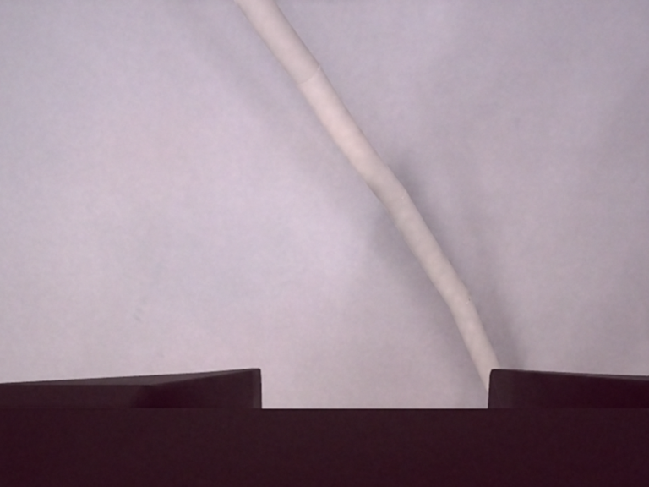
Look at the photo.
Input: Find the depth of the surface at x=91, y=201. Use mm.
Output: The surface at x=91, y=201 has a depth from the camera of 191 millimeters.
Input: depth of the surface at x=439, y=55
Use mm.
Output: From the viewpoint of this photo, the surface at x=439, y=55 is 171 millimeters away.
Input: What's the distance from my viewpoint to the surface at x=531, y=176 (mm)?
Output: From where the picture was taken, the surface at x=531, y=176 is about 185 millimeters away.
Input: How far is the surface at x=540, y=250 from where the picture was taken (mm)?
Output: The surface at x=540, y=250 lies at roughly 194 millimeters from the camera.
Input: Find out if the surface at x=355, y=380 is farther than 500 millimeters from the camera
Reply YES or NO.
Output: NO
